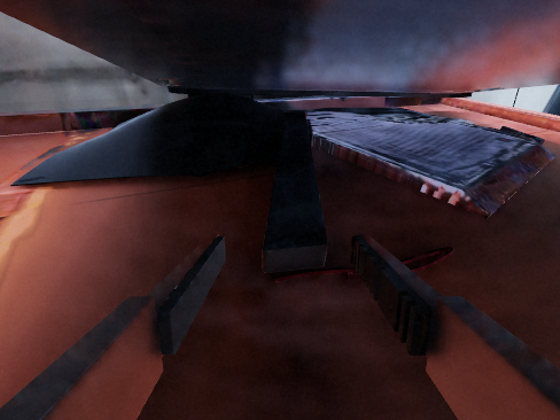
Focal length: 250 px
Query: Identify whichever of the thin red strand at (328, 271) and the dark flat sheet at (171, 131) lies farther from the camera. Answer in a sentence.
Result: From the camera's viewpoint, the farther of the thin red strand at (328, 271) and the dark flat sheet at (171, 131) is the dark flat sheet.
Query: Tell me if the dark rectangular block at (298, 227) is farther away than the point at (297, 57).
Result: No.
Query: Hey, which is nearer the camera, the flat grey slab at (397, 115) or the point at (321, 233)? Answer in a sentence.
Result: Looking at the flat grey slab at (397, 115) and the point at (321, 233), the camera sits closer to the point at (321, 233).
Query: Find the distance between the point at (436, 152) and the camera. Answer in a sentence.
Result: From the lens, the point at (436, 152) is about 22.2 cm away.
Query: the depth at the point at (503, 157)? Tell me briefly.
Result: The point at (503, 157) is at a depth of 21.3 cm.
Query: How far is the point at (456, 15) from where the picture was taken? Answer in a sentence.
Result: The point at (456, 15) appears at a camera distance of 9.4 cm.
